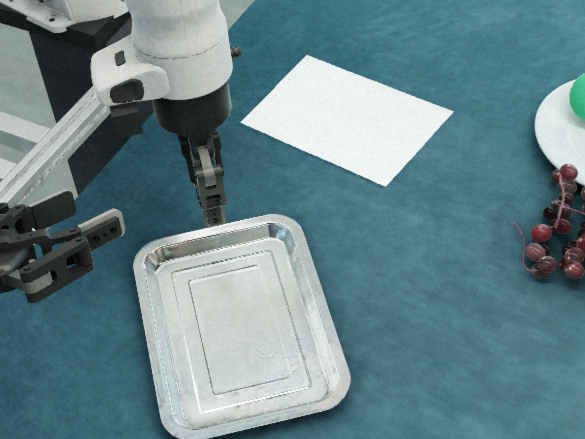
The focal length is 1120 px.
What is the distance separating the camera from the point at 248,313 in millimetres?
1145

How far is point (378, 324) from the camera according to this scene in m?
1.128

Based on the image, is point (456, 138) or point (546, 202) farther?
point (456, 138)

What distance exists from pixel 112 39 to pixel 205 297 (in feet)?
1.559

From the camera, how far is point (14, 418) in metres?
1.081

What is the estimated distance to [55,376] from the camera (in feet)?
3.647

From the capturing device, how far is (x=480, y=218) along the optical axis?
121.6cm

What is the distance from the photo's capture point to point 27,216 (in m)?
0.881

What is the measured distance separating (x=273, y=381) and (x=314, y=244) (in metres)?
0.183

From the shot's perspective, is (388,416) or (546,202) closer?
(388,416)

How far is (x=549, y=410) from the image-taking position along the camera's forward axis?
104.6 cm

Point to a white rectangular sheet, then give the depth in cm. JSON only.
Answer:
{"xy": [371, 121], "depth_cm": 133.1}

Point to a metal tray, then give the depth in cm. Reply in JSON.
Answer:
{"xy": [275, 327], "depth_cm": 113.0}

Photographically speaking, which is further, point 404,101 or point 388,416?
point 404,101

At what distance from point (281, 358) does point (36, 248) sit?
0.318 meters

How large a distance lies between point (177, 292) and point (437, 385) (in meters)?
0.289

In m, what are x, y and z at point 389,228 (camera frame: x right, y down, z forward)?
(0.106, 0.010, 1.215)

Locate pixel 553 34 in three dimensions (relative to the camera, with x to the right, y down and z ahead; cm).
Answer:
(33.2, -23.5, 142.1)

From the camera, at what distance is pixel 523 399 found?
105.6 cm
